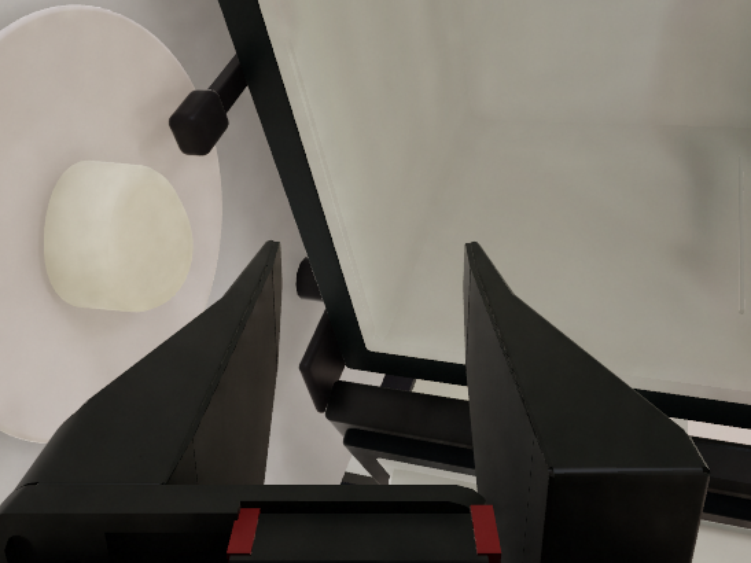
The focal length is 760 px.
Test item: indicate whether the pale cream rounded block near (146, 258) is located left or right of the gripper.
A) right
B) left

B

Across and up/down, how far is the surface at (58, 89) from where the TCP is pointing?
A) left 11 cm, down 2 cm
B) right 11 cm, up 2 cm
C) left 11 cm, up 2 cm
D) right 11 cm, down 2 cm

C

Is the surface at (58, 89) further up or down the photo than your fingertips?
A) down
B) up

B

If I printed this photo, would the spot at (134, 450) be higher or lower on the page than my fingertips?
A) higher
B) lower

B

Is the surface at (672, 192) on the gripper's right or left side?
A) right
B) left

A

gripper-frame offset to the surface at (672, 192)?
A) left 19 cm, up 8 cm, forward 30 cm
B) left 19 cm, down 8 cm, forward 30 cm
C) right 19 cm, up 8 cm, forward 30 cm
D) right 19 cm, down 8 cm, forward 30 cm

D

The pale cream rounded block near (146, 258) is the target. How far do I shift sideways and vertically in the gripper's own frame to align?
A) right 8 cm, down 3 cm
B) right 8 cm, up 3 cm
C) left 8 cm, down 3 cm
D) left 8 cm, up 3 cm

C

